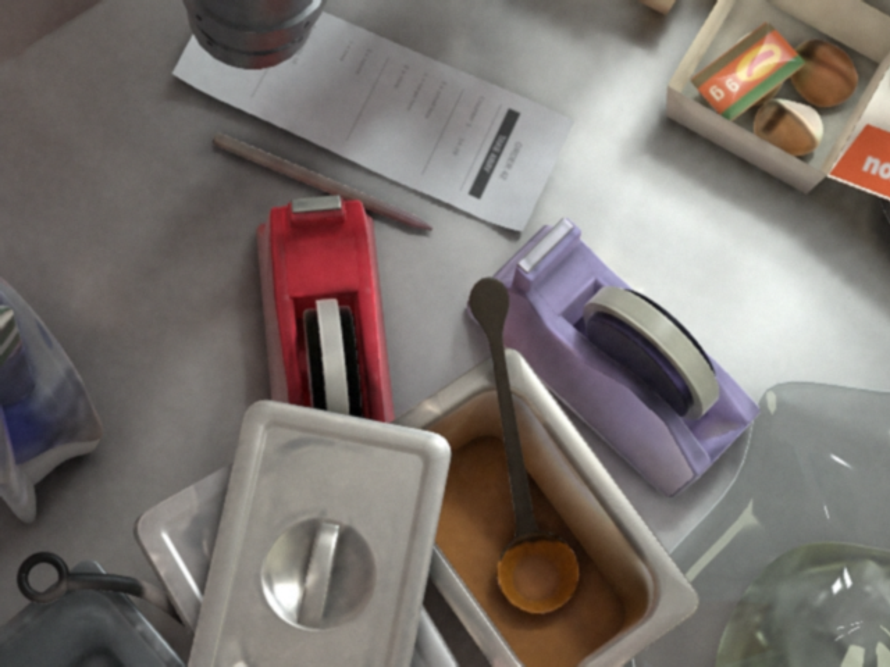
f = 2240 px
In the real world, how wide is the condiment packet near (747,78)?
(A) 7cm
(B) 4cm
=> (B) 4cm
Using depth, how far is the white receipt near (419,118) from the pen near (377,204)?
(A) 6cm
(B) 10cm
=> (A) 6cm
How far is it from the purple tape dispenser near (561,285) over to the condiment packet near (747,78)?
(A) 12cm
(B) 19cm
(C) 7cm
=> (B) 19cm
